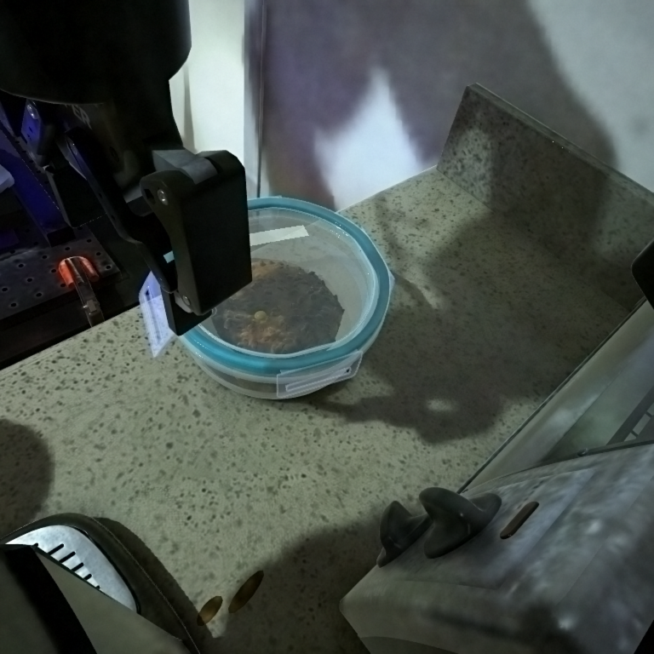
Please determine how far apart the food container at (266, 387) and the spot at (248, 624) are. Use cm.
approx 14.2 centimetres
Camera distance of the food container at (266, 387)? Use cm.
32.2 centimetres.
how far away is the spot at (537, 126) from the camera in this shot
Use cm.
47.4 centimetres from the camera.
which one closer to camera, the spot at (248, 624) or the spot at (357, 591)?
It's the spot at (357, 591).
Give me the depth of the spot at (383, 345). Use cm.
41.9 centimetres or so.
How much distance separates the camera from the spot at (421, 550)? Use cm.
Estimated at 20.5 centimetres.
Is it the case that the spot at (16, 190) lies farther from the camera than the spot at (391, 640)?
Yes
